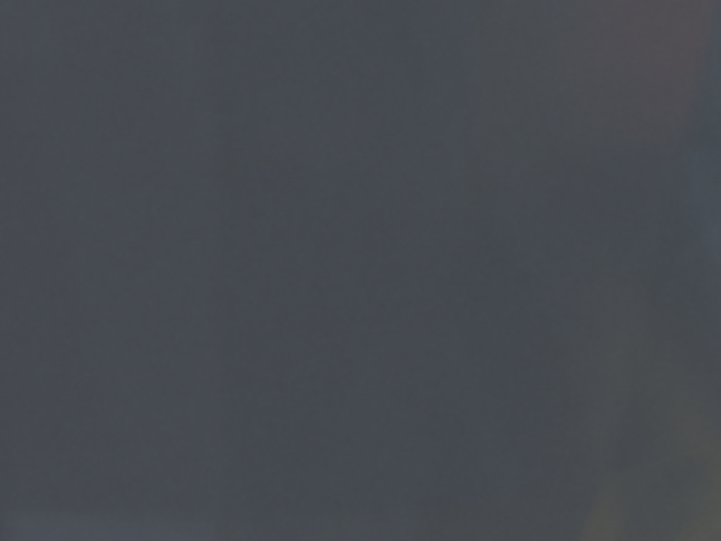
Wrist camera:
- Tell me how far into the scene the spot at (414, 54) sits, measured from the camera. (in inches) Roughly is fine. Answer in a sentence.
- The spot at (414, 54) is at a depth of 1 in.
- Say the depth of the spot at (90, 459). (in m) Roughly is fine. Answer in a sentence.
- From the viewpoint of this photo, the spot at (90, 459) is 0.03 m away.
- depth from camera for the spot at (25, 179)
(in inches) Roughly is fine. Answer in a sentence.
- The z-distance from the camera to the spot at (25, 179) is 1 in.
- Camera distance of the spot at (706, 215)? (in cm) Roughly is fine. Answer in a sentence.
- The z-distance from the camera to the spot at (706, 215) is 3 cm.
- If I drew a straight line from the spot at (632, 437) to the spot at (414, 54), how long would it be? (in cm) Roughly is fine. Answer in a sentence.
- The direct distance between the spot at (632, 437) and the spot at (414, 54) works out to 1 cm.
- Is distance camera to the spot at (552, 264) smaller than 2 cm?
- no
